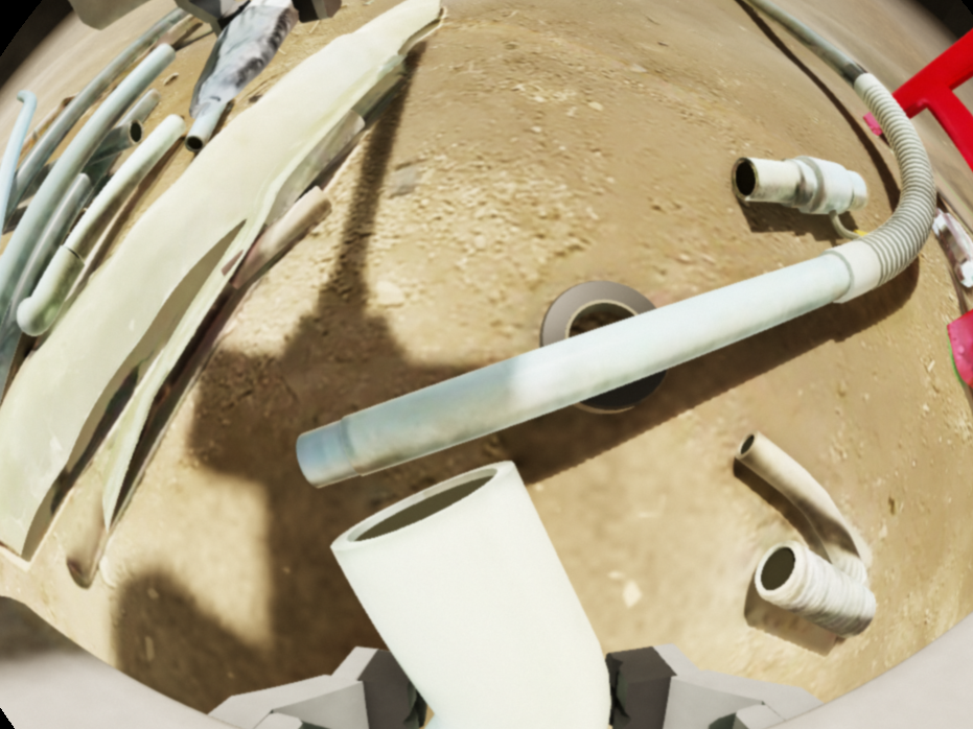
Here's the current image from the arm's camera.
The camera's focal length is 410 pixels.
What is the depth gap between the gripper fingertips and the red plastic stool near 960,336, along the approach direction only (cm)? 10
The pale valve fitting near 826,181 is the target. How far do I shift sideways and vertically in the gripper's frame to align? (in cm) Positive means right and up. 22, 22
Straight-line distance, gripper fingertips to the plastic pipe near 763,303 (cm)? 20
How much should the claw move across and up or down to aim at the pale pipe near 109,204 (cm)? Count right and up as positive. -36, 25
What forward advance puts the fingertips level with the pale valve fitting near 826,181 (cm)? 8
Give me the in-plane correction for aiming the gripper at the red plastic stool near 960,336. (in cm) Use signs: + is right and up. 40, 13
